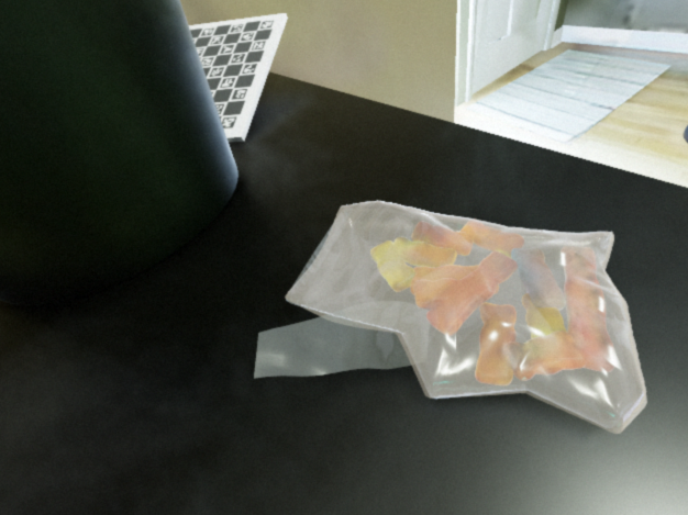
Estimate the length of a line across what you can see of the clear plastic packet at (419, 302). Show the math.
Real span ≈ 13.7 cm
Edges: (293, 283), (632, 335)
Apparent span = √((632 - 293)² + (335 - 283)²) = 343 px
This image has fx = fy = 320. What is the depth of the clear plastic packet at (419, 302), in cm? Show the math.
Depth = focal length · real span / apparent span = 320 · 13.7 / 343 = 12.8 cm
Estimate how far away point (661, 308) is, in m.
0.135
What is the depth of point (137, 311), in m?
0.174
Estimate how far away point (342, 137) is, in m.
0.284
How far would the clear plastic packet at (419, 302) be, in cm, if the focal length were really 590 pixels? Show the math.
Depth = focal length · real span / apparent span = 590 · 13.7 / 343 = 23.6 cm
